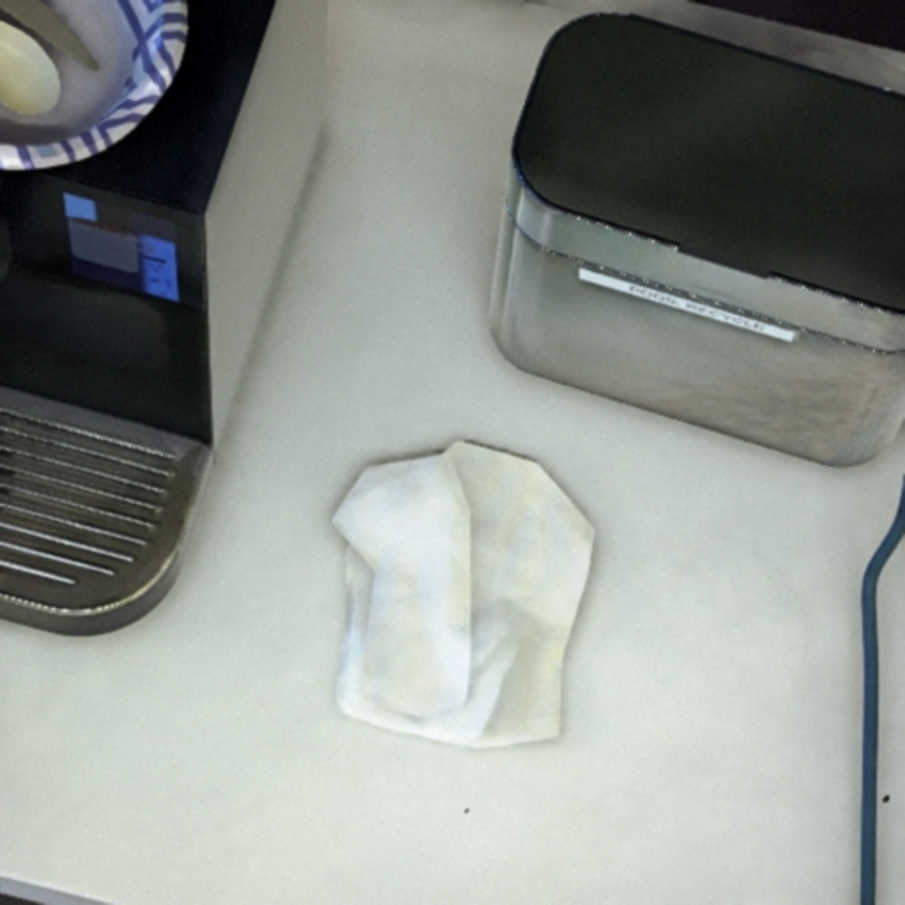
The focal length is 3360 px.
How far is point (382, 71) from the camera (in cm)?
198.4
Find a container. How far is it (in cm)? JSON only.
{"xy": [778, 235], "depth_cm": 171.6}
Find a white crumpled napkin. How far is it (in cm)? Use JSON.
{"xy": [432, 601], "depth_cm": 184.4}
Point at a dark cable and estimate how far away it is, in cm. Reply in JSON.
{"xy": [866, 863], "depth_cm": 179.0}
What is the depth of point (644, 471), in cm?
189.7
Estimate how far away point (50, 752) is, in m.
1.818
